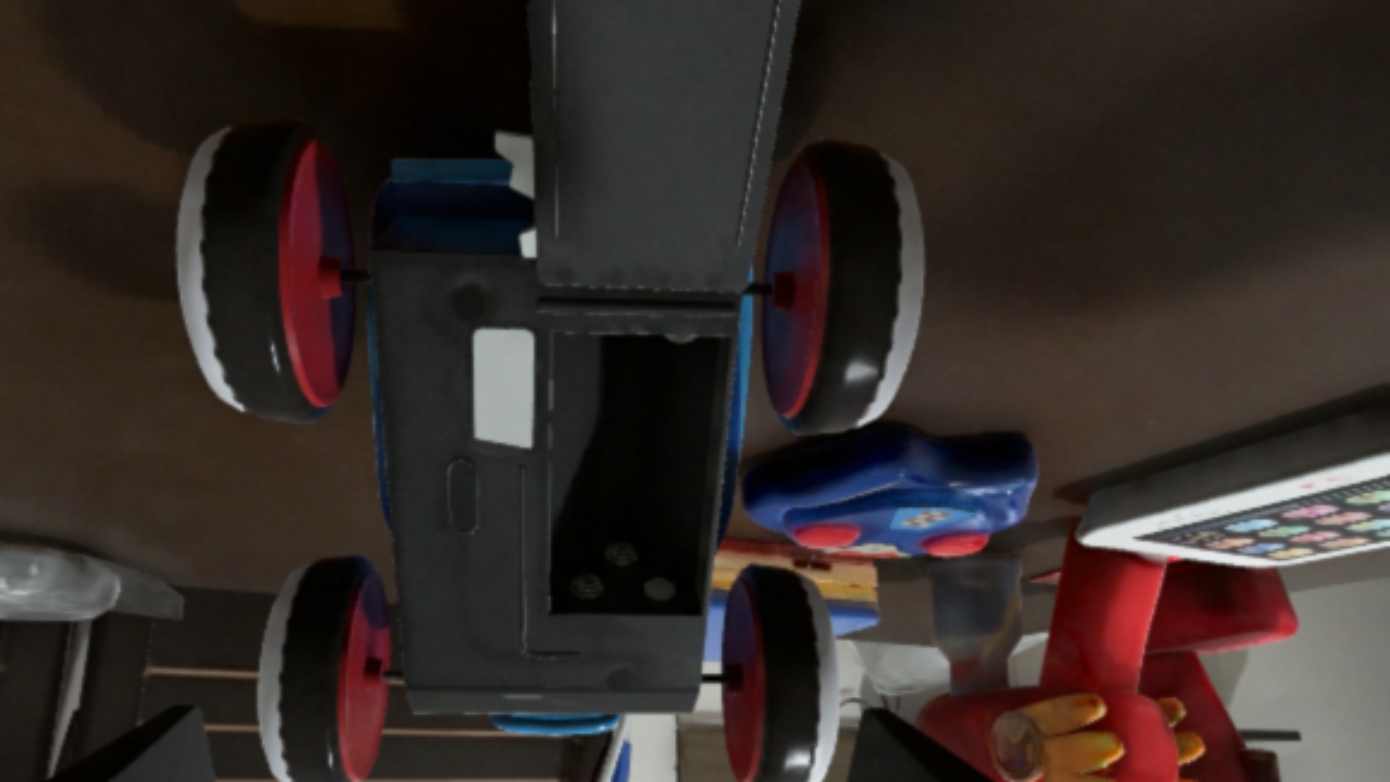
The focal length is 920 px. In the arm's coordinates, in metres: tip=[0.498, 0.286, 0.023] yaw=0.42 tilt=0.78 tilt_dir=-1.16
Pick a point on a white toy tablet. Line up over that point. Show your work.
White toy tablet: pixel (1297, 480)
Spot straight below the gripper: (552, 236)
Error right in the picture ≈ 0.248 m
Error up in the picture ≈ -0.160 m
Picture right, in the arm's axes = (cos(yaw), sin(yaw)) = (cos(0.42), sin(0.42)) = (0.913, 0.408)
Picture up, in the arm's axes = (-sin(yaw), cos(yaw)) = (-0.408, 0.913)
Move = error right × picture right + error up × picture up = 0.248 × (0.913, 0.408) + (-0.160) × (-0.408, 0.913) = (0.292, -0.045) m
Target = tip + move = (0.498, 0.286) + (0.292, -0.045) = (0.790, 0.241) m
Length of the move = √(0.292² + (-0.045)²) = 0.295 m
Lined up to begin with (within 0.02 m)? 0.295 ≥ 0.02, so no
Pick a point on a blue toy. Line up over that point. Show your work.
Blue toy: pixel (866, 511)
Spot straight below the gripper: (552, 236)
Error right in the picture ≈ 0.111 m
Error up in the picture ≈ -0.192 m
Picture right, in the arm's axes = (cos(yaw), sin(yaw)) = (cos(0.42), sin(0.42)) = (0.913, 0.408)
Picture up, in the arm's axes = (-sin(yaw), cos(yaw)) = (-0.408, 0.913)
Move = error right × picture right + error up × picture up = 0.111 × (0.913, 0.408) + (-0.192) × (-0.408, 0.913) = (0.180, -0.130) m
Target = tip + move = (0.498, 0.286) + (0.180, -0.130) = (0.678, 0.156) m
Length of the move = √(0.180² + (-0.130)²) = 0.222 m
Lined up to begin with (within 0.02 m)? 0.222 ≥ 0.02, so no
